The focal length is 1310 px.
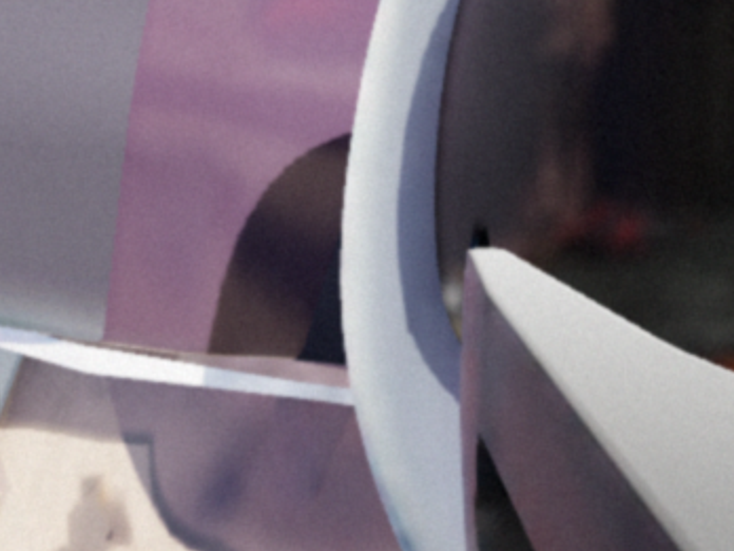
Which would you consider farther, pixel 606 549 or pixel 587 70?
pixel 587 70

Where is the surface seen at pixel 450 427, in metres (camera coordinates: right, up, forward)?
(0.020, -0.037, 0.317)

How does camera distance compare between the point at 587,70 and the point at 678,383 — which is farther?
the point at 587,70

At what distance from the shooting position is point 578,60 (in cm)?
22.7

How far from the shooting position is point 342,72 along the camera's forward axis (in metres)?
0.918

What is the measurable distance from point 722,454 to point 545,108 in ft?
0.654

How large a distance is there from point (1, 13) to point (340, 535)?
1012 mm

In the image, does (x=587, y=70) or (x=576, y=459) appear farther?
(x=587, y=70)

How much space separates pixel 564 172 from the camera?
0.230 m

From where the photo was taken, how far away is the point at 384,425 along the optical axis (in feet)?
1.154

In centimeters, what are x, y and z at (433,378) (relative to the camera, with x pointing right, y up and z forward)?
(1.7, -2.6, 32.6)

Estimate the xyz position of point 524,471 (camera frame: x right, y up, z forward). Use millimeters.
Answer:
(8, -10, 63)

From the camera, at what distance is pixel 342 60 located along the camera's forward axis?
0.919 metres

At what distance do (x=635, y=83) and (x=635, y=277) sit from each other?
0.101 feet

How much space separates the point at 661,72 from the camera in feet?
0.657

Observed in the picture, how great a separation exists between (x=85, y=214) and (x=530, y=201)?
0.683 m

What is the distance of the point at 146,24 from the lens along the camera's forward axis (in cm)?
85.5

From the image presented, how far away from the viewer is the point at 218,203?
91.9 centimetres

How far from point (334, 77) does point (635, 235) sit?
725 millimetres

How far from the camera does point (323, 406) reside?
5.924 ft

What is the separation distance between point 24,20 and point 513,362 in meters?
0.792
